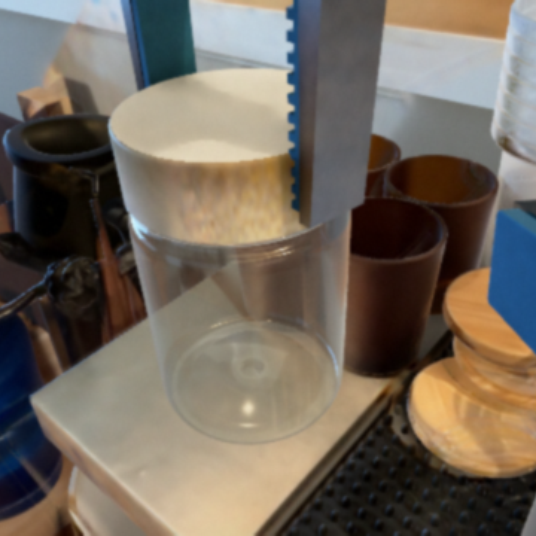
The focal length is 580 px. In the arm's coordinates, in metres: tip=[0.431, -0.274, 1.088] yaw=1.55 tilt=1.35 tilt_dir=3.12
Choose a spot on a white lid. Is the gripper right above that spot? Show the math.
White lid: at (189, 158)
Where the gripper would land: below the image
Gap right in the image: about -0.007 m
Gap up in the image: about 0.042 m
Image right, in the arm's axes = (cos(yaw), sin(yaw)) = (cos(1.55), sin(1.55)) = (0.021, 1.000)
Image up, in the arm's axes = (-sin(yaw), cos(yaw)) = (-1.000, 0.021)
Move = gap right * image right + gap up * image up = -0.007 * (0.021, 1.000) + 0.042 * (-1.000, 0.021) = (-0.042, -0.006) m
Goal = tip + move = (0.431, -0.274) + (-0.042, -0.006) = (0.389, -0.280) m
Distance to move = sqrt((-0.042)^2 + (-0.006)^2) = 0.042 m
Lined up (within 0.02 m)? 0.042 >= 0.02, so no
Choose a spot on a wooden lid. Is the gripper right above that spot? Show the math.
Wooden lid: at (432, 407)
Where the gripper would land: below the image
Gap right in the image: about 0.092 m
Gap up in the image: about 0.121 m
Image right, in the arm's axes = (cos(yaw), sin(yaw)) = (cos(1.55), sin(1.55)) = (0.021, 1.000)
Image up, in the arm's axes = (-sin(yaw), cos(yaw)) = (-1.000, 0.021)
Move = gap right * image right + gap up * image up = 0.092 * (0.021, 1.000) + 0.121 * (-1.000, 0.021) = (-0.119, 0.095) m
Goal = tip + move = (0.431, -0.274) + (-0.119, 0.095) = (0.312, -0.179) m
Distance to move = sqrt((-0.119)^2 + 0.095^2) = 0.152 m
Lined up (within 0.02 m)? 0.152 >= 0.02, so no
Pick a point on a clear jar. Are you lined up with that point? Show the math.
Clear jar: at (279, 337)
Where the gripper would land: below the image
Gap right in the image: about 0.010 m
Gap up in the image: about 0.040 m
Image right, in the arm's axes = (cos(yaw), sin(yaw)) = (cos(1.55), sin(1.55)) = (0.021, 1.000)
Image up, in the arm's axes = (-sin(yaw), cos(yaw)) = (-1.000, 0.021)
Move = gap right * image right + gap up * image up = 0.010 * (0.021, 1.000) + 0.040 * (-1.000, 0.021) = (-0.040, 0.011) m
Goal = tip + move = (0.431, -0.274) + (-0.040, 0.011) = (0.391, -0.263) m
Distance to move = sqrt((-0.040)^2 + 0.011^2) = 0.041 m
Lined up (within 0.02 m)? 0.041 >= 0.02, so no
